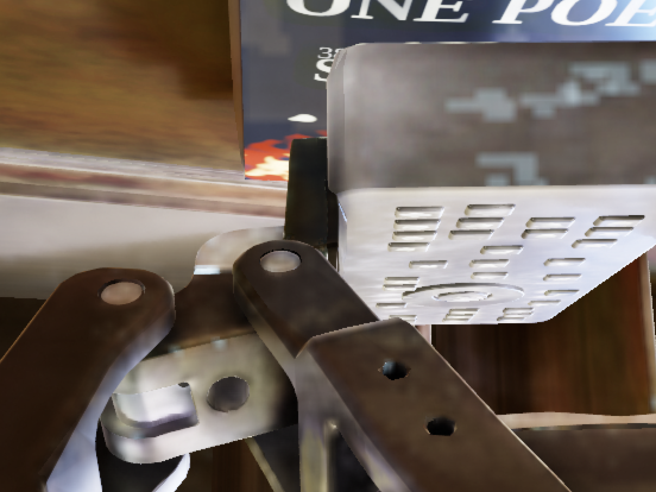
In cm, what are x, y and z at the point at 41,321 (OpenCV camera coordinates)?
(-3.1, 0.8, 11.1)

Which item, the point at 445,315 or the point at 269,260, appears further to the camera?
the point at 445,315

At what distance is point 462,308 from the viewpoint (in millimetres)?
242

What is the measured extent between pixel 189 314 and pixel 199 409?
0.037ft

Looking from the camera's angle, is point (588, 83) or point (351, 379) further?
point (588, 83)

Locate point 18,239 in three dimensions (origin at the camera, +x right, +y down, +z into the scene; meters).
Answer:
(-0.148, -0.003, 0.485)

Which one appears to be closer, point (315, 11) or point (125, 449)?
point (125, 449)

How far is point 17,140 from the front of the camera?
37.6 centimetres

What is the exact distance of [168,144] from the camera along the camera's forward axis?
0.379 m

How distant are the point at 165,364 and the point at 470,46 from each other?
0.064m

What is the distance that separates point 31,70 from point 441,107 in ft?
0.677

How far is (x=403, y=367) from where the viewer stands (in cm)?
9.6

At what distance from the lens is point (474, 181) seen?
0.454 feet

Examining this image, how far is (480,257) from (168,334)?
0.080m

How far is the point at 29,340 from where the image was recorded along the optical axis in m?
0.108

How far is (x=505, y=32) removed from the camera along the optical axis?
0.705 feet

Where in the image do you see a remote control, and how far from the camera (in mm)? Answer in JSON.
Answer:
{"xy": [471, 165], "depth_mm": 139}

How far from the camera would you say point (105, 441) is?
0.419 feet
